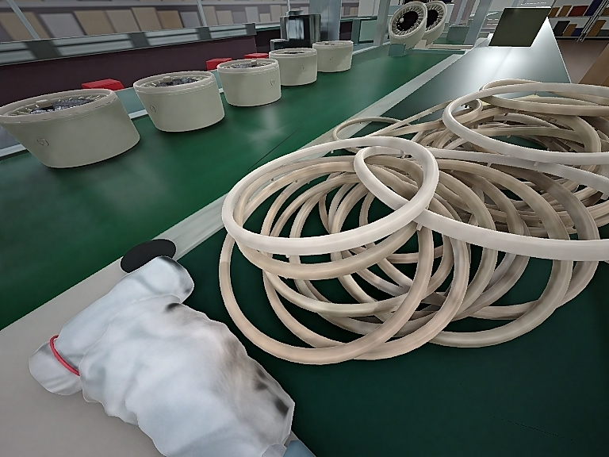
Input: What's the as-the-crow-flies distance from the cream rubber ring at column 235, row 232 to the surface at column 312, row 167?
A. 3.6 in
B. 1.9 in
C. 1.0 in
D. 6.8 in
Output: A
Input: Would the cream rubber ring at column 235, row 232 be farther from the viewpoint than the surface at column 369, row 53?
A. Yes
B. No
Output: B
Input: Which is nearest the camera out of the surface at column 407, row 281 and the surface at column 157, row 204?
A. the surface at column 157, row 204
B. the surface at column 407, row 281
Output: B
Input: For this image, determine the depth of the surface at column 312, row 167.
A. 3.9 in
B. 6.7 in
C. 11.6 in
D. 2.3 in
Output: B
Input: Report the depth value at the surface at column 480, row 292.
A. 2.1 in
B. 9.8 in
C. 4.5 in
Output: C
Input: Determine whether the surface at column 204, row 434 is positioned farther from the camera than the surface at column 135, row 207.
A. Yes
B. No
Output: B
